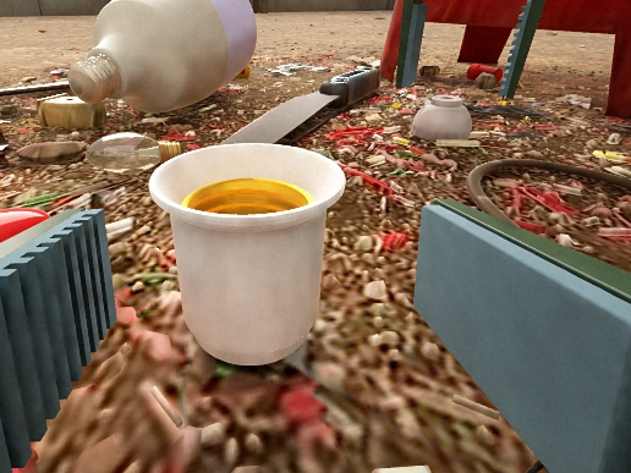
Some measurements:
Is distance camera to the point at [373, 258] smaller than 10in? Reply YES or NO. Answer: YES
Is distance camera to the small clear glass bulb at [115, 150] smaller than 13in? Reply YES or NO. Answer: YES
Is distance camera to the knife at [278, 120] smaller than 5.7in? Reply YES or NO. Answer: NO
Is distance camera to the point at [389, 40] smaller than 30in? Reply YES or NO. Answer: YES
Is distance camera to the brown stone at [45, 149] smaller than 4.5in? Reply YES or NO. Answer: NO
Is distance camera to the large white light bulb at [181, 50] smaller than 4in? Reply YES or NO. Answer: NO
